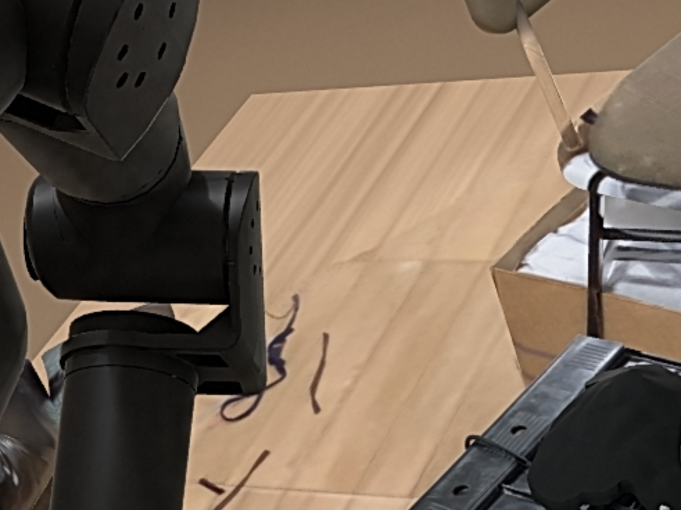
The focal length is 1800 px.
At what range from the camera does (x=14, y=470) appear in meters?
2.17

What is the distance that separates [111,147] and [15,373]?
13.0cm

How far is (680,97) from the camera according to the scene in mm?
2223

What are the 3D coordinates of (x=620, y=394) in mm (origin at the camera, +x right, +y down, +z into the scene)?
(234, 117, 1500)

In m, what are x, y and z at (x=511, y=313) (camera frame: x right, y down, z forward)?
(0.229, 0.079, 2.407)

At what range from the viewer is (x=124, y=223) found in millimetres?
981

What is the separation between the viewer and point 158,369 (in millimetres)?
1005

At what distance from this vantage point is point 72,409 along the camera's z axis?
1.00 meters

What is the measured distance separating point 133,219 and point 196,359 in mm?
95

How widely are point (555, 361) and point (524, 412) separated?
75mm

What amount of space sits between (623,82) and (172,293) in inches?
54.82

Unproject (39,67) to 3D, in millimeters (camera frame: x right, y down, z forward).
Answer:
(-118, -74, 710)

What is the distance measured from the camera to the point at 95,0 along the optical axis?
2.277ft

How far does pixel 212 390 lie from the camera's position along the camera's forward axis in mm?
1065

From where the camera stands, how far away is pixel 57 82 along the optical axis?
71.2 cm

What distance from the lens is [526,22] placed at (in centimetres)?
216.4

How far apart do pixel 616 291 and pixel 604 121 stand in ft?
0.71
